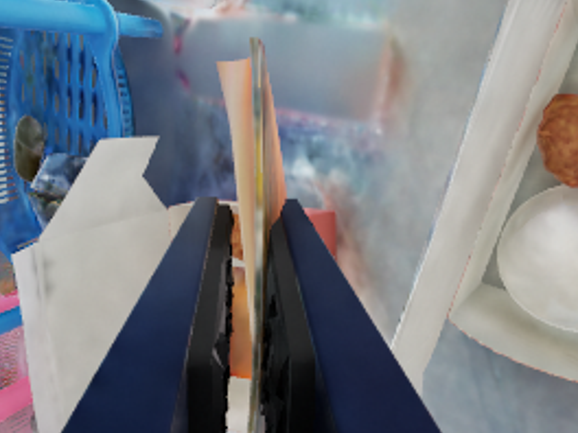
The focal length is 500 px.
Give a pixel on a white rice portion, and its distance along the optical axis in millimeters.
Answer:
(576, 263), 274 millimeters

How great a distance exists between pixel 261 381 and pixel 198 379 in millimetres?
36

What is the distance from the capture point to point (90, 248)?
0.328 meters

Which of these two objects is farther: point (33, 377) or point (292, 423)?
point (33, 377)

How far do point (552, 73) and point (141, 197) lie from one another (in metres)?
0.266

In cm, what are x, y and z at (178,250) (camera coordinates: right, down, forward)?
(-1.4, 0.4, 5.9)

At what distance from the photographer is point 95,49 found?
1.227 ft

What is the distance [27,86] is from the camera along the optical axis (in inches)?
18.61

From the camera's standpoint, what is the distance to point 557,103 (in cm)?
28.5

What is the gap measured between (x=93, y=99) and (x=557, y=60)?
0.353 m

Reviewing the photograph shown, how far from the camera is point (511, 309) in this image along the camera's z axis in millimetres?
327

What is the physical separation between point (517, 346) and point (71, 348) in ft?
0.927

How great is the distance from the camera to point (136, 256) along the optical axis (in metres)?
0.360

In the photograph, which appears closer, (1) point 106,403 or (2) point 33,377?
(1) point 106,403

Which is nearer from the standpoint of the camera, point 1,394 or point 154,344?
point 154,344

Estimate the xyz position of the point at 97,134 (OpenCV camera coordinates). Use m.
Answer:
(-0.176, -0.073, 0.444)

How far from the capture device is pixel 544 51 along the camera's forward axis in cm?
24.5

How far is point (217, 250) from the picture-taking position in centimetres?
6.3
